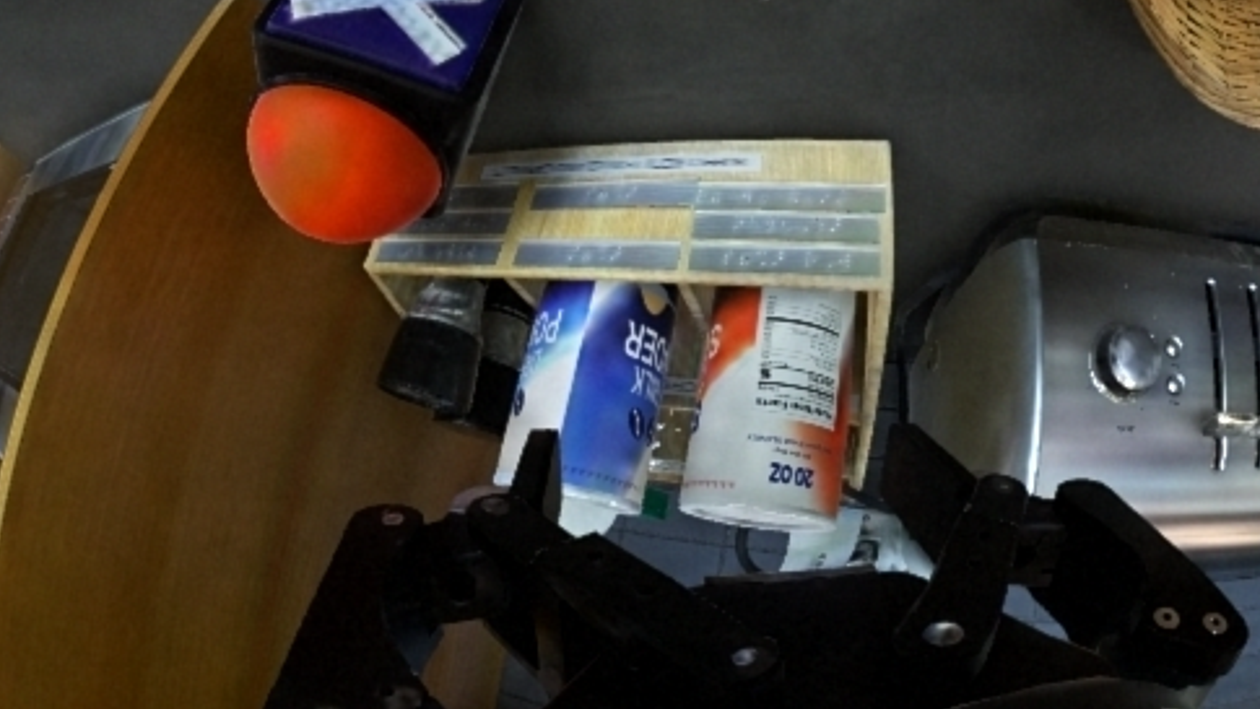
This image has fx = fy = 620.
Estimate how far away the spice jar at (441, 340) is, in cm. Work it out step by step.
Actual size ≈ 5.1 cm
Endpoints: (395, 331), (480, 348)
Apparent size = √((480 - 395)² + (348 - 331)²) = 87 px
Depth = focal length · actual size / apparent size = 620 · 5.1 / 87 = 36.3 cm
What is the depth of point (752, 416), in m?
0.27
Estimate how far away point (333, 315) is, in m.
0.34
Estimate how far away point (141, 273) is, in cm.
21.9
